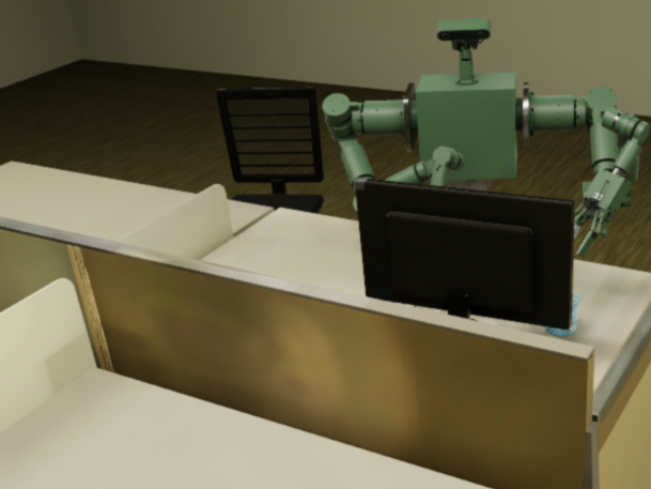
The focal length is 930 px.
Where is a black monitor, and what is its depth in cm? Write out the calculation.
Location: (435, 238)
Endpoints: (360, 242), (572, 265)
Apparent size = sqrt((572 - 360)^2 + (265 - 242)^2) = 213 px
Physical size: about 56.2 cm
Distance from the camera = focal length * physical size / apparent size = 930 * 56.2 / 213 = 245.4 cm
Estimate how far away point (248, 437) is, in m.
2.310
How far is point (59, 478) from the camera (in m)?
2.218
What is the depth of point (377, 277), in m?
2.456
